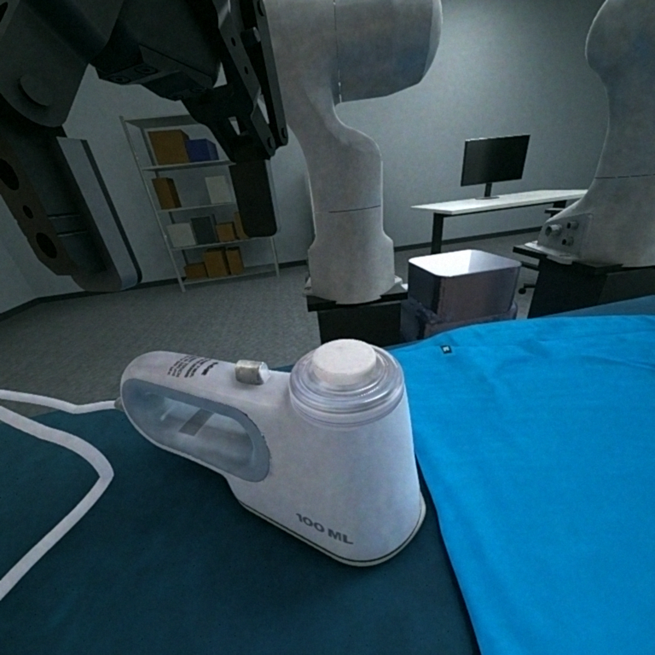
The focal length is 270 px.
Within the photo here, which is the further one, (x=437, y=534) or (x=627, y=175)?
(x=627, y=175)

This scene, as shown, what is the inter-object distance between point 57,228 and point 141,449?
0.734ft

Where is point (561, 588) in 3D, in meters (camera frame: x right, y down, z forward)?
(0.109, 0.121, 0.126)

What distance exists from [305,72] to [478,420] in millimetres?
425

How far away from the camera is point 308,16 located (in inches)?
12.04

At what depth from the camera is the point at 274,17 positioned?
0.31 metres

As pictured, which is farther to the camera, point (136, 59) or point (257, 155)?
point (257, 155)

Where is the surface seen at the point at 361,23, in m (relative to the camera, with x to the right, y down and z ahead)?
(0.038, -0.341, 0.304)

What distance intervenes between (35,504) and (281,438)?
0.20 metres

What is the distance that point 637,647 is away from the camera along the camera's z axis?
0.11 metres

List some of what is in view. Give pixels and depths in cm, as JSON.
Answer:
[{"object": "white steamer", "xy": [360, 475], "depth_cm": 11.9}]

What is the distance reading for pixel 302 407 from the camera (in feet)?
0.38

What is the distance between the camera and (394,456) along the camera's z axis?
0.403 ft

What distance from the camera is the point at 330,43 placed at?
31.5cm

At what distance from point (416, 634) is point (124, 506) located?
19.0 centimetres

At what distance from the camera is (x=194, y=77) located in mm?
97

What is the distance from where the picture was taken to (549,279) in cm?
57.7

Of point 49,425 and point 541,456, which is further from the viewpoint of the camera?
point 49,425
